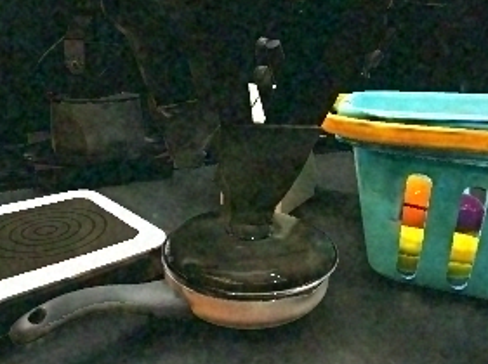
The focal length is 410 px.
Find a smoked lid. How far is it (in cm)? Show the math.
Position in the image: (244, 252)
Endpoints: (161, 251), (338, 257)
Span in pixels = sqrt((338 - 161)^2 + (257 - 251)^2) = 177 px
Real span: about 11.5 cm
Depth = focal length * real span / span in pixels = 410 * 11.5 / 177 = 26.6 cm
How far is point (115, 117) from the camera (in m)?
0.54
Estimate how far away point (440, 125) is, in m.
0.24
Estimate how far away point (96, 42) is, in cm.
55.2
